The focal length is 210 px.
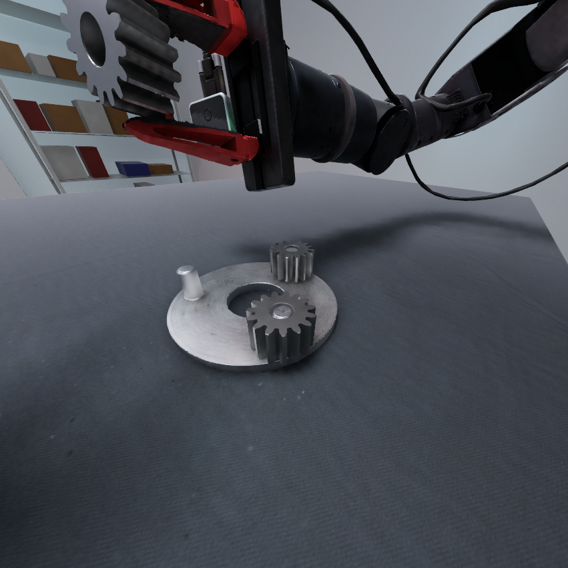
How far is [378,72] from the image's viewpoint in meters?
0.191

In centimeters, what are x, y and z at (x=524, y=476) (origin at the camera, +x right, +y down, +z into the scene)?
(10.9, 8.8, 7.4)

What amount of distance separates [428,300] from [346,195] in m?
0.519

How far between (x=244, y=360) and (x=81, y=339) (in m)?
0.121

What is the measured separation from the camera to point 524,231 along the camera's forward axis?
368mm

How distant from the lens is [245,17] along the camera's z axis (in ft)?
0.490

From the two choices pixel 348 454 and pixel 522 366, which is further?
pixel 522 366

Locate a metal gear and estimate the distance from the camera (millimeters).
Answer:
[115, 23], 101 millimeters

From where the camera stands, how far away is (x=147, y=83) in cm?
11.4

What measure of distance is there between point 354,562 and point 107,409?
13.0cm

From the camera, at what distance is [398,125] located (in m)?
0.233

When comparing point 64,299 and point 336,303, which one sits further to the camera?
point 64,299

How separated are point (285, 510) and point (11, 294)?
0.921ft

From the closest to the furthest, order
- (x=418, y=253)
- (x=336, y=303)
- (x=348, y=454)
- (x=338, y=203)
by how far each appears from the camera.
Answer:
(x=348, y=454) → (x=336, y=303) → (x=418, y=253) → (x=338, y=203)

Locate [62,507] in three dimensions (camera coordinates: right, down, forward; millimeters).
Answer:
(-84, 88, 78)

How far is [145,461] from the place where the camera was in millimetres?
90

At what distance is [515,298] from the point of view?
19.0 cm

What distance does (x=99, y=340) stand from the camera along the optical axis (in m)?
0.154
